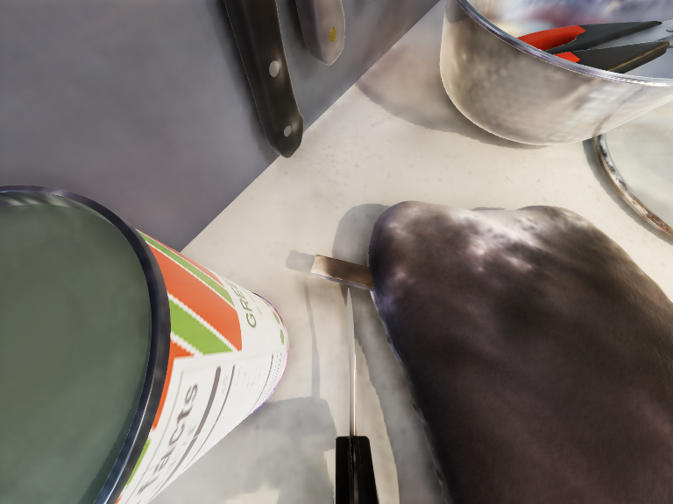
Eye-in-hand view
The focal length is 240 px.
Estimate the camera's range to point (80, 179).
Around 9.9 centimeters.

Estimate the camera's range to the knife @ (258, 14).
Around 9.6 centimeters.

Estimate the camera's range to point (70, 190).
Around 9.8 centimeters.

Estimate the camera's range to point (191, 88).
Around 11.3 centimeters.

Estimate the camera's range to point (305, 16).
Around 12.1 centimeters.

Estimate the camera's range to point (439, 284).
Around 11.8 centimeters.

